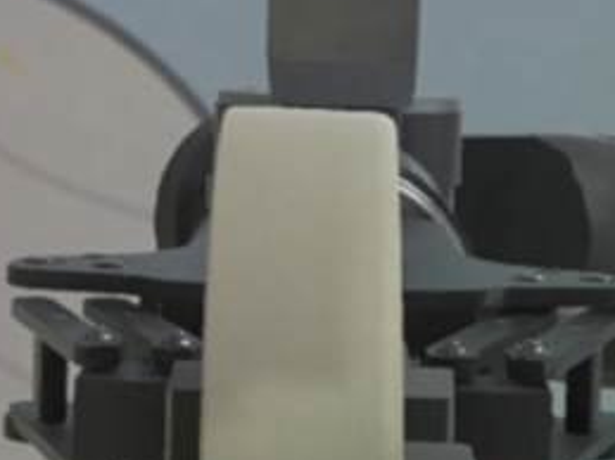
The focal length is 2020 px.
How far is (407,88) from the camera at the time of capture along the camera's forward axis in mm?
410

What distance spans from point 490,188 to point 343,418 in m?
0.364

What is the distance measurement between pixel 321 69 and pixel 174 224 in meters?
0.122

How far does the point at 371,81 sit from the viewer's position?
1.335ft

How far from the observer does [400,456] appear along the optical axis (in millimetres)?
170

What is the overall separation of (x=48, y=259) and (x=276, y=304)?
12.2 centimetres

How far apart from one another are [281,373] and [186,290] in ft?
0.348

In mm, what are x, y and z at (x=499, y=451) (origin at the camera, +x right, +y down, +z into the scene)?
(23, 27, 246)

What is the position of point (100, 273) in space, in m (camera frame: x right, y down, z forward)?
(-0.029, 0.006, 0.282)

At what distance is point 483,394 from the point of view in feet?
0.804

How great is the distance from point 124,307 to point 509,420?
0.213ft

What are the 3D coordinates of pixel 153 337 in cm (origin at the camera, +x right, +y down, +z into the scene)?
(-2.0, 1.4, 25.7)

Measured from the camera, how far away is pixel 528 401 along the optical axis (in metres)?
0.245

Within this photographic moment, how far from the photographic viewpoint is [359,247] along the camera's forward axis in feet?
0.583

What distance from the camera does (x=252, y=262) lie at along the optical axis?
17.6 centimetres

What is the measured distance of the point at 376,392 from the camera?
17.1 cm

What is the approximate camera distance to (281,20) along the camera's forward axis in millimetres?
395
